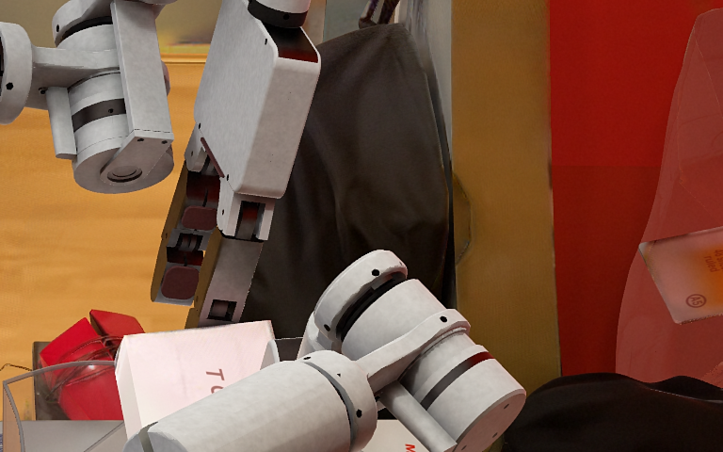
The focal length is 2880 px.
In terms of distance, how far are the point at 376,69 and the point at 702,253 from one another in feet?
1.587

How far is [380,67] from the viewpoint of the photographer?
324.8 centimetres

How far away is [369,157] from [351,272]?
138.8 cm

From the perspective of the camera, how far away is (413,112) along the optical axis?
3196 mm

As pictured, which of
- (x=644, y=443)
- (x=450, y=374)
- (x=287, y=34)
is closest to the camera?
(x=450, y=374)

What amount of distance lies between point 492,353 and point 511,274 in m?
0.096

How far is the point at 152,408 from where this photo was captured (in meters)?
2.239

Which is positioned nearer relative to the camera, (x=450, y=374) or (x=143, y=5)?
(x=450, y=374)

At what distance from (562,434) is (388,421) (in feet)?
1.025

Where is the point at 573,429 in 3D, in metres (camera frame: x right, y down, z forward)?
(0.222, 0.213, 3.006)

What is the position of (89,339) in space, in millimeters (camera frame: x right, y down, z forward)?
(-319, 133, 3384)

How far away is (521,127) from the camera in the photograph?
318.0cm

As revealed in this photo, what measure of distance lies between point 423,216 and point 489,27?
0.245 meters

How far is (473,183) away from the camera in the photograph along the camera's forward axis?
3162mm

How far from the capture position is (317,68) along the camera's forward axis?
2.227 meters

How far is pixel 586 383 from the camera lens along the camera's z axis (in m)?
3.077

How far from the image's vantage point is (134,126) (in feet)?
7.626

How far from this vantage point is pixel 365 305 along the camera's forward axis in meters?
1.750

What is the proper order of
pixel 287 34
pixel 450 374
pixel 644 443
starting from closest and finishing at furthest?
pixel 450 374 < pixel 287 34 < pixel 644 443

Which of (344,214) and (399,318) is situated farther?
(344,214)

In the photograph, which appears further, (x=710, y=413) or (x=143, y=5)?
(x=710, y=413)

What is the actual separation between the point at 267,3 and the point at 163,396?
0.319 m

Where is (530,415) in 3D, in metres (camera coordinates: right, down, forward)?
(0.177, 0.199, 3.016)
